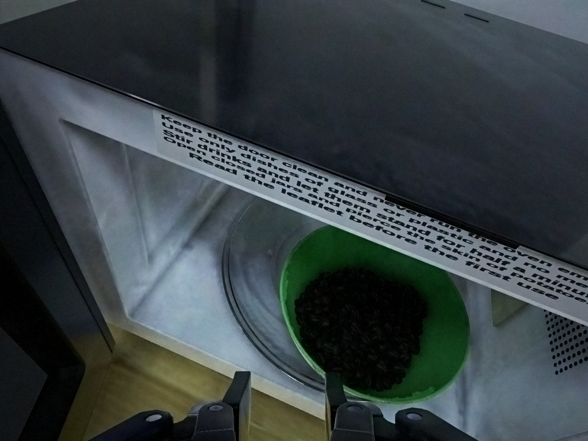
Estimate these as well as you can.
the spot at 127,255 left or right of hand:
Left
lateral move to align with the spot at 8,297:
Left 14.4 cm
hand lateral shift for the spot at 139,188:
Left 11.2 cm
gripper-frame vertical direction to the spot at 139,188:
Up
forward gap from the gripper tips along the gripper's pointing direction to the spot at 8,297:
1.4 cm
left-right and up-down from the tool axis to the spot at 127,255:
Left 12.5 cm, up 6.3 cm
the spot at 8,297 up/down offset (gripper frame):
Up 4.3 cm
